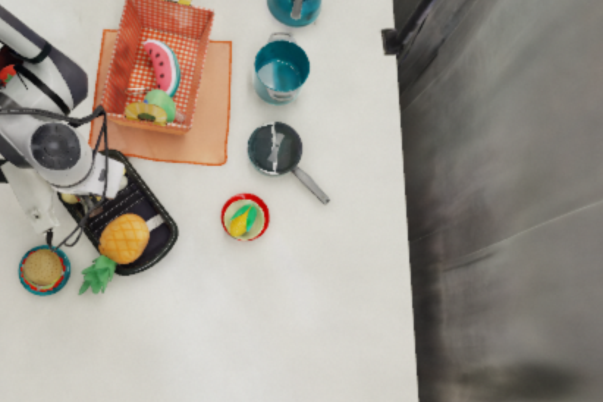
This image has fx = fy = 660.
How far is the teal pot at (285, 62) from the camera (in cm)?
145.0
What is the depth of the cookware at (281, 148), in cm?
133.2
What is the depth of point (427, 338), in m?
1.532
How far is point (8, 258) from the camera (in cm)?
129.9
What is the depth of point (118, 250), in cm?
124.3
